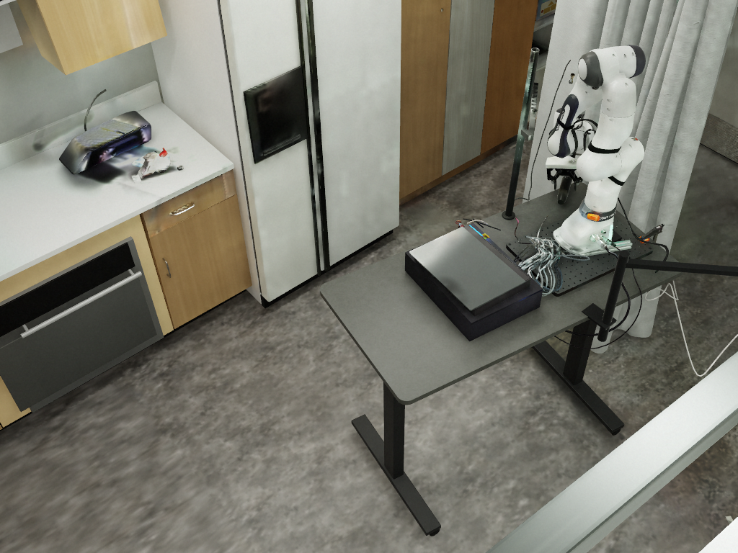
- the kitchen cabinet door at x=205, y=245 camera range (m): 3.9
- the black box at x=521, y=307 / the kitchen drawer at x=169, y=217 distance (m): 1.6
- depth at the kitchen drawer at x=169, y=217 (m): 3.6
- the kitchen cabinet door at x=205, y=245–pixel x=679, y=526 distance (m): 2.4
